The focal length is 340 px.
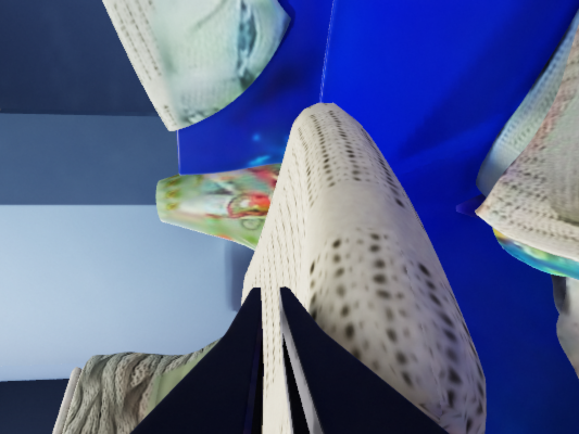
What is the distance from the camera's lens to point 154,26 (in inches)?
16.78

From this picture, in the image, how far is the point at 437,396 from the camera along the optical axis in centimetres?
8.4

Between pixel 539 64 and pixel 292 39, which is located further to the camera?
pixel 539 64

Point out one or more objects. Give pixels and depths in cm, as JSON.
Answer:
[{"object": "heaped bag", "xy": [159, 361], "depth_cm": 72.1}]

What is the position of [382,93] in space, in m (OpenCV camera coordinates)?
(0.136, -0.181, 0.504)

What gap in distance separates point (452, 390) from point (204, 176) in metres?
0.613

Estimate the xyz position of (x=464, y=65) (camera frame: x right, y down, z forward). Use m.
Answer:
(0.245, -0.213, 0.492)

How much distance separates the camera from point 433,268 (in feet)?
0.416

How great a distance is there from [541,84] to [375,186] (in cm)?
49.8

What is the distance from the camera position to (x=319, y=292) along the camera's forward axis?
0.374ft

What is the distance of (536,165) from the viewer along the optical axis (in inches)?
15.91

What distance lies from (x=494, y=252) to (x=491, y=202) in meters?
0.202

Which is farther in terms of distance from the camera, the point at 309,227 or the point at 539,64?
the point at 539,64

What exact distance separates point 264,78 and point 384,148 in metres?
0.224

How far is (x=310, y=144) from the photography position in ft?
0.698

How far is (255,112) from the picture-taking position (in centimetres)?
54.4

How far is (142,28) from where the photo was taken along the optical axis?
426 mm

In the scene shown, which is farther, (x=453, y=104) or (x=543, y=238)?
(x=453, y=104)
